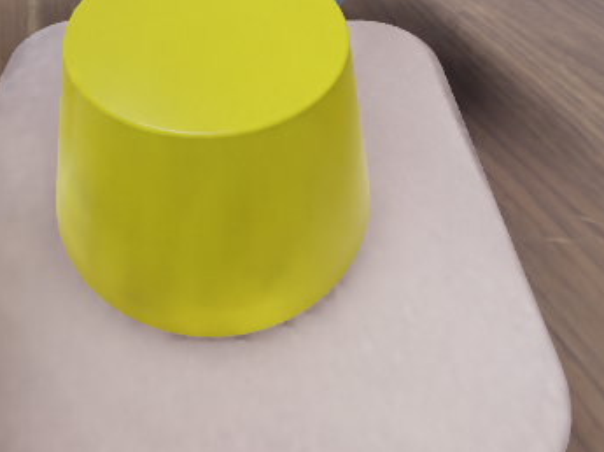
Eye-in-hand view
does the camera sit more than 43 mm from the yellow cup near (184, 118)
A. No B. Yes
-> A
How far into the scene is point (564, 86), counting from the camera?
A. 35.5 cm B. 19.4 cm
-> B
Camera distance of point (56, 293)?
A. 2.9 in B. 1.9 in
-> B
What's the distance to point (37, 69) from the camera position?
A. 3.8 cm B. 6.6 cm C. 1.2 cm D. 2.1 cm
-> B
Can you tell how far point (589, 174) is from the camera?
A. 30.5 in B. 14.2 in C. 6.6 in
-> C
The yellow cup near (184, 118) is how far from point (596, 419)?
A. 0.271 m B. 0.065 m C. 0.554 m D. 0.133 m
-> D
